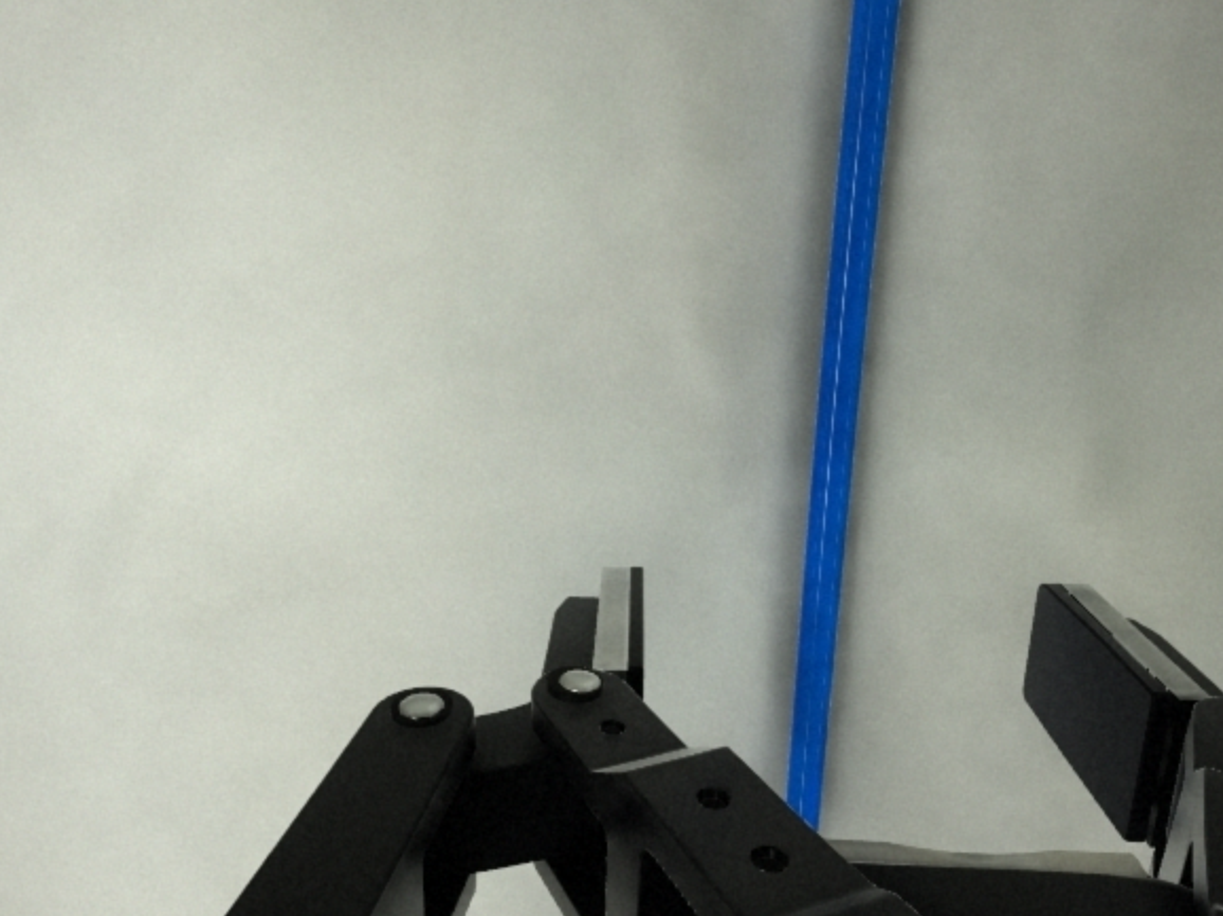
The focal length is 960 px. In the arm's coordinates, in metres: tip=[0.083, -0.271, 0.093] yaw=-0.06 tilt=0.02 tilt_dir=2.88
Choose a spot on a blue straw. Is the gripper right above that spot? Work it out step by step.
Blue straw: at (860, 212)
Where the gripper would land: (790, 530)
Gap right in the picture ≈ 0.006 m
Gap up in the picture ≈ 0.066 m
Picture right, in the arm's axes = (cos(yaw), sin(yaw)) = (cos(-0.06), sin(-0.06)) = (0.998, -0.060)
Picture up, in the arm's axes = (-sin(yaw), cos(yaw)) = (0.060, 0.998)
Move = gap right × picture right + gap up × picture up = 0.006 × (0.998, -0.060) + 0.066 × (0.060, 0.998) = (0.010, 0.066) m
Goal = tip + move = (0.083, -0.271) + (0.010, 0.066) = (0.093, -0.205) m
Distance to move = √(0.010² + 0.066²) = 0.067 m
Lined up (within 0.02 m)? 0.067 ≥ 0.02, so no
